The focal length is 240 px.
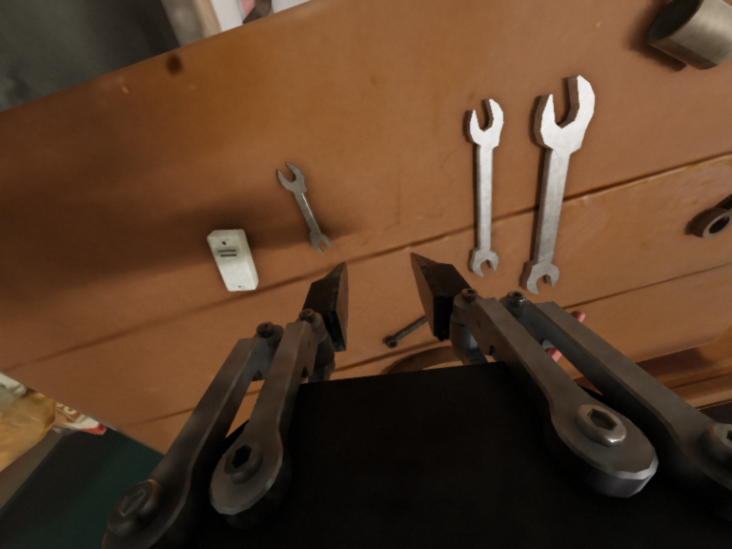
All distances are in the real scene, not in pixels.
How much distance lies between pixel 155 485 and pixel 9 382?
0.464m

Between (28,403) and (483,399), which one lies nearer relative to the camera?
(483,399)

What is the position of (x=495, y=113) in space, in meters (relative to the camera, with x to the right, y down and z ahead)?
(0.081, -0.101, 0.147)

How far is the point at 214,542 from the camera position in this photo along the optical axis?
34 millimetres

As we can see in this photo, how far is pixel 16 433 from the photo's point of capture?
263mm

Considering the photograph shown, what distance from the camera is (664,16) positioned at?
0.134m

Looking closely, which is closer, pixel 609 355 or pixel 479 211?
pixel 609 355

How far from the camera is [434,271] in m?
0.103

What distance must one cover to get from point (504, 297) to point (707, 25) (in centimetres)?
19.7

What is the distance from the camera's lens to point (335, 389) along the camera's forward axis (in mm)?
54

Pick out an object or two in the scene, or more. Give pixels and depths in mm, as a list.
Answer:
- small rectangular box [243,276]: 181 mm
- bright medium spanner [484,196]: 177 mm
- grey spanner [546,232]: 200 mm
- dark ring spanner [719,216]: 209 mm
- small spanner [294,186]: 158 mm

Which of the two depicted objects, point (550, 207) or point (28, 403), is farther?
point (28, 403)

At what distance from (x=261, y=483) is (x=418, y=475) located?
0.024 m

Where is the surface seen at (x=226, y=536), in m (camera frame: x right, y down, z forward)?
(-0.020, 0.038, 0.034)

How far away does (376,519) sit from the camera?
0.033 metres

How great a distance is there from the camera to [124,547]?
0.029 meters

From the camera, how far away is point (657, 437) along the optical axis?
0.035 m

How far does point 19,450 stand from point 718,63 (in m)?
0.713
